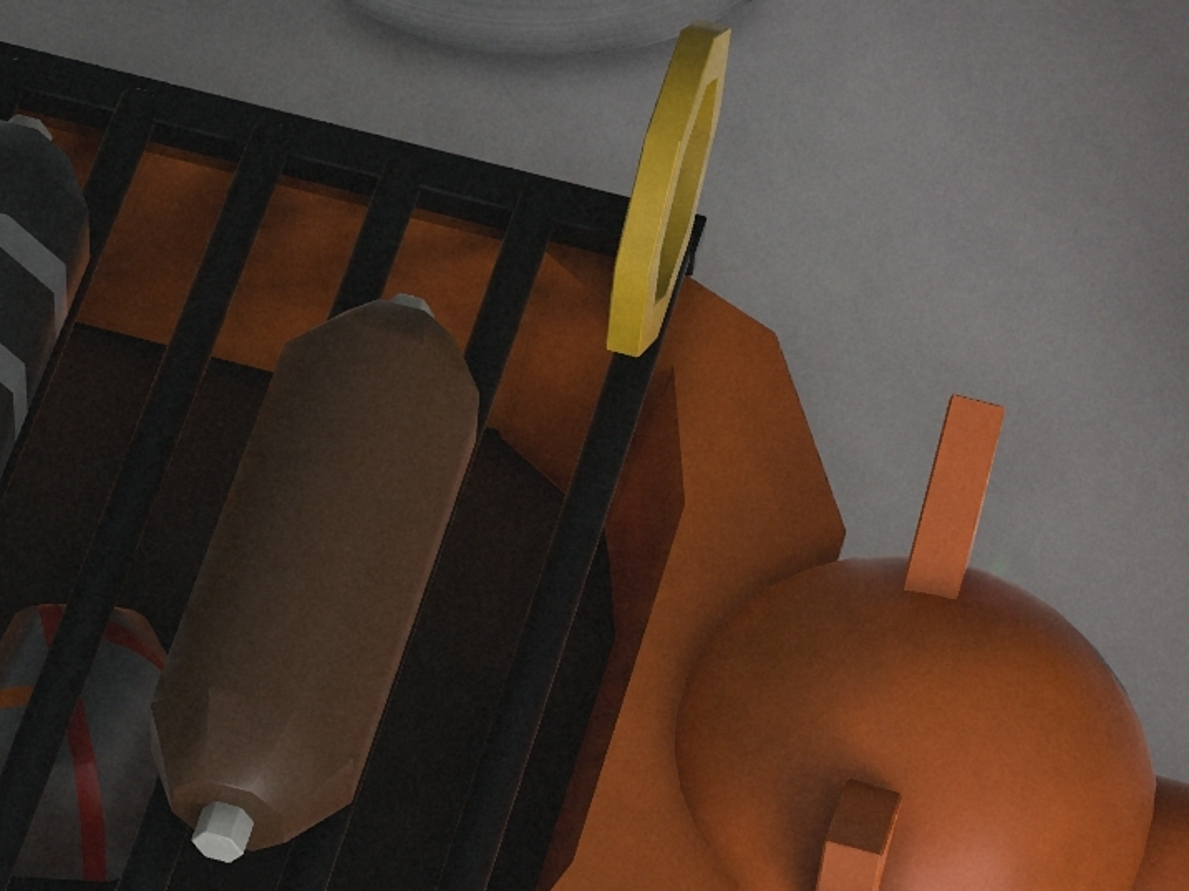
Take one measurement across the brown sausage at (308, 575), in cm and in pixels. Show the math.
Real span ≈ 2.3 cm
Endpoints: (210, 541), (415, 613)
Span in the image = √((415 - 210)² + (613 - 541)²) = 217 px
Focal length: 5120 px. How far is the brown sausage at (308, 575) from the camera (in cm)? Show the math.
Depth = focal length · real span / span in the image = 5120 · 2.3 / 217 = 54.3 cm
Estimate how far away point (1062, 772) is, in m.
0.540
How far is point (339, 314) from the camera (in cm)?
57.5
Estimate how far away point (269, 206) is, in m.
0.596
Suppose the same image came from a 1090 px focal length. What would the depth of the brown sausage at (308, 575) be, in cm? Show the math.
Depth = focal length · real span / span in the image = 1090 · 2.3 / 217 = 11.6 cm
